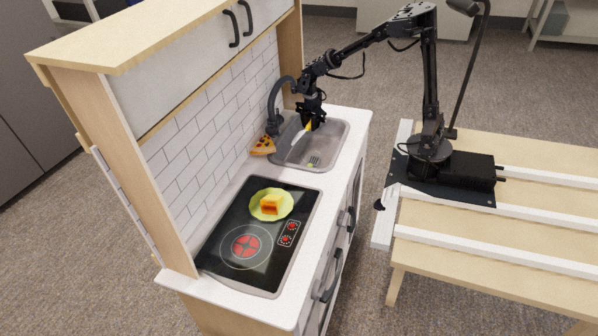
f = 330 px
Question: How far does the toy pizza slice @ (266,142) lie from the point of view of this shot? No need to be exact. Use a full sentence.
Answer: The toy pizza slice @ (266,142) has a depth from the camera of 89 centimetres.

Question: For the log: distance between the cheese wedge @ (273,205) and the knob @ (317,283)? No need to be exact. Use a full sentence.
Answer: Measured in 3D, the distance from the cheese wedge @ (273,205) to the knob @ (317,283) is 18 centimetres.

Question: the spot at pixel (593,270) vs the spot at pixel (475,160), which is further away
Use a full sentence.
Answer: Seen from the camera, of the spot at pixel (593,270) and the spot at pixel (475,160) the further one is the spot at pixel (475,160).

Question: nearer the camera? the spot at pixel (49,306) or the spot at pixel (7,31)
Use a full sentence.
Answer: Comparing the spot at pixel (49,306) and the spot at pixel (7,31), the smaller distance from the camera belongs to the spot at pixel (49,306).

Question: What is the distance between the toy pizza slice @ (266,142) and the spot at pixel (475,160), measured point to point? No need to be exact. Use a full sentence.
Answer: The segment joining the toy pizza slice @ (266,142) and the spot at pixel (475,160) has a length of 52 centimetres.

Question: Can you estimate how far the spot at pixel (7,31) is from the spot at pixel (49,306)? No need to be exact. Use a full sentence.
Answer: The straight-line distance between the spot at pixel (49,306) and the spot at pixel (7,31) is 115 centimetres.

